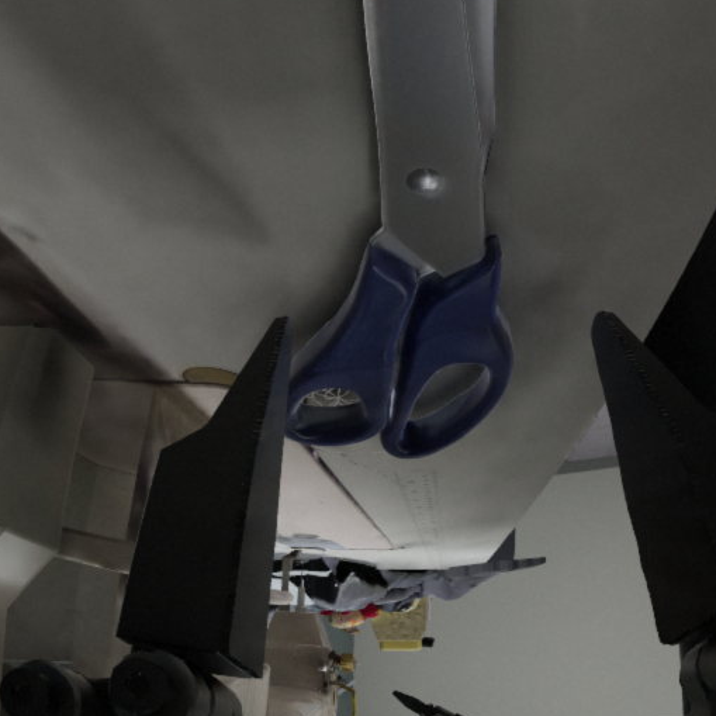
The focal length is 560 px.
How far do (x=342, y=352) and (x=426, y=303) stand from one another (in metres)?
0.023

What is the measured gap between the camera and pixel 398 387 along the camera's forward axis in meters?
0.139

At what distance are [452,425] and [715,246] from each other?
0.358m

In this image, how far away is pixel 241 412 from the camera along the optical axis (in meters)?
0.077

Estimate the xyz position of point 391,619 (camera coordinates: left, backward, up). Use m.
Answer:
(-0.074, -1.247, -0.635)

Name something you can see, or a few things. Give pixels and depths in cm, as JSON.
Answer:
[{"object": "cream sewing machine", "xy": [82, 547], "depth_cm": 14.4}, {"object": "blue handled scissors", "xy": [419, 27], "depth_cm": 5.7}]

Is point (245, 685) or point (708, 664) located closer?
point (708, 664)

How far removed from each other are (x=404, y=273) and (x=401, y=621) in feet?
4.327

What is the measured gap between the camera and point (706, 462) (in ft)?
0.216

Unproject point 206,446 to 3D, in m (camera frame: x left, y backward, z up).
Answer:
(0.020, -0.072, -0.012)

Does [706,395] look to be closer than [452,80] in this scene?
No

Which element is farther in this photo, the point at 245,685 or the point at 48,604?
the point at 48,604

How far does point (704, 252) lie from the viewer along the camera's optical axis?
1.263ft

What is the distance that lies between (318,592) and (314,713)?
1.058ft

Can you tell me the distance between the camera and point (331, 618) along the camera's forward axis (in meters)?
0.776

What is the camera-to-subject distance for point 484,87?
67 millimetres

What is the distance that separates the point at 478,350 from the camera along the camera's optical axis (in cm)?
12.2

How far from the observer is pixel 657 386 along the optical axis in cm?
7.8
